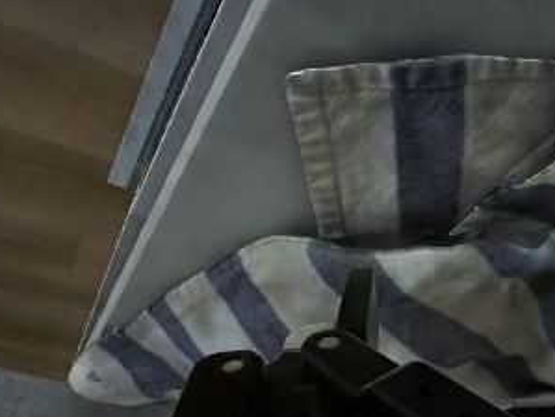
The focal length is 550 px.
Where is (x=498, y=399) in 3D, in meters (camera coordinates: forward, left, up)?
(0.222, -0.095, -0.083)

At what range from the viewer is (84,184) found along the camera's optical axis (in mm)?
1169

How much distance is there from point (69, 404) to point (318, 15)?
0.277 metres

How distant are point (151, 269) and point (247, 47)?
0.387 ft

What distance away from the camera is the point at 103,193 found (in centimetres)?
118.5

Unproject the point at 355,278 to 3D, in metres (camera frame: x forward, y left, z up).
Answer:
(0.145, -0.021, -0.019)

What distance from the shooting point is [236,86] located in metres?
0.156

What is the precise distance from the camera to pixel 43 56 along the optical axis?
93.7 centimetres

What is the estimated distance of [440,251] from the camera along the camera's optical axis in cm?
17.2

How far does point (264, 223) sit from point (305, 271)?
2.4 cm

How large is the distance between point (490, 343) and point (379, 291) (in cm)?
6.5

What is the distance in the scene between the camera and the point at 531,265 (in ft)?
0.516

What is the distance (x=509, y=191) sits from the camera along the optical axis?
15.7 cm

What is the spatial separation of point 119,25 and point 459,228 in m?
0.794

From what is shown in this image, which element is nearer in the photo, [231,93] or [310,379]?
[310,379]

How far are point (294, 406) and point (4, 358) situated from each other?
1991 millimetres

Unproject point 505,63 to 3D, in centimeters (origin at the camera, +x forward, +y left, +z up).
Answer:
(13.3, -5.9, 3.7)

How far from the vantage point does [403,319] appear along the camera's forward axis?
0.617ft

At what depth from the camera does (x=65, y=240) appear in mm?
1329
